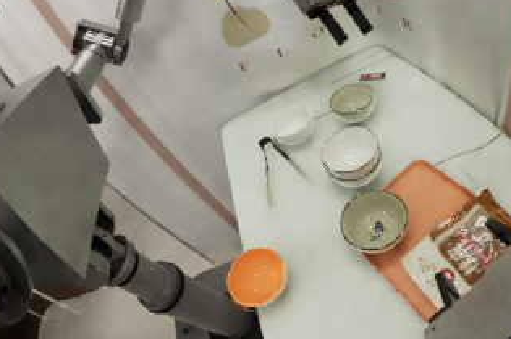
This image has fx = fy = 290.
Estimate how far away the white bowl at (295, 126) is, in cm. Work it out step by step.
True size ≈ 11.4 cm
Opposite edges: (271, 135), (313, 114)
Size in the image = sqrt((313 - 271)^2 + (135 - 114)^2) = 47 px
Distance from the camera = focal length * true size / size in the image = 290 * 11.4 / 47 = 70.3 cm
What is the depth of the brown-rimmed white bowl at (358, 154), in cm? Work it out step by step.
True size ≈ 11.4 cm
Opposite edges: (321, 152), (378, 152)
Size in the image = 378 - 321 = 57 px
Distance from the camera = focal length * true size / size in the image = 290 * 11.4 / 57 = 58.0 cm
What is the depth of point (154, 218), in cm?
117.1
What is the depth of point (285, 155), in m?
0.705
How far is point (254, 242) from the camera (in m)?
0.583
